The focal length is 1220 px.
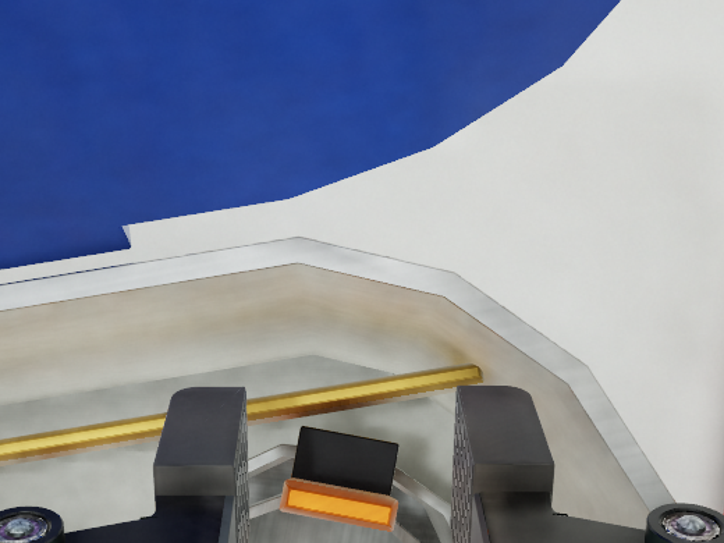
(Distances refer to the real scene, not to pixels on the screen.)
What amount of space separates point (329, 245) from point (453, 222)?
0.404 ft

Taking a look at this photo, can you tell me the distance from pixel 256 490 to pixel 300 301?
8.5 centimetres

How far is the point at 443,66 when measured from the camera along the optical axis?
11.4 centimetres

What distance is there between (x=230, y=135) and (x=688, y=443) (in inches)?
6.38

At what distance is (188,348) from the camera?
201mm

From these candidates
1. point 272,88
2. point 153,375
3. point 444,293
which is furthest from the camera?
point 153,375

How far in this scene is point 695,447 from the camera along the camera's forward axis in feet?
0.823

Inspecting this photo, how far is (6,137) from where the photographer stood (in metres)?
0.112

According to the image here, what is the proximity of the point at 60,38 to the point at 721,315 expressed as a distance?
0.613ft

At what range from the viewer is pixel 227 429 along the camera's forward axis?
121 millimetres

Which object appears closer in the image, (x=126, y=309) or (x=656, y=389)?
(x=126, y=309)

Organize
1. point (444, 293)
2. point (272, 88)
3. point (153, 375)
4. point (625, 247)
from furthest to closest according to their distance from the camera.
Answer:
point (625, 247)
point (153, 375)
point (444, 293)
point (272, 88)

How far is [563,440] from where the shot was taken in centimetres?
15.6

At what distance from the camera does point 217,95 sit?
0.366 ft

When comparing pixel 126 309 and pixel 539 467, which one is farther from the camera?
pixel 126 309

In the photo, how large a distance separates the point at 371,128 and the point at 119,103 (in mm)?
26

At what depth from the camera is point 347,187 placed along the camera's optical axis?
258 millimetres

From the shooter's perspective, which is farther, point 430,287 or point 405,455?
point 405,455

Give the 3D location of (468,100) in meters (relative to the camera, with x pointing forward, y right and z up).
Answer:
(0.120, 0.010, 0.017)

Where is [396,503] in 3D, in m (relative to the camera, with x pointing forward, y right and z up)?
(0.145, 0.004, -0.028)

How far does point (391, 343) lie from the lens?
194 millimetres

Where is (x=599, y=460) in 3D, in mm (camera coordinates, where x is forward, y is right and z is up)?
(142, 28, -22)

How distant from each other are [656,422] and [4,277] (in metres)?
0.139
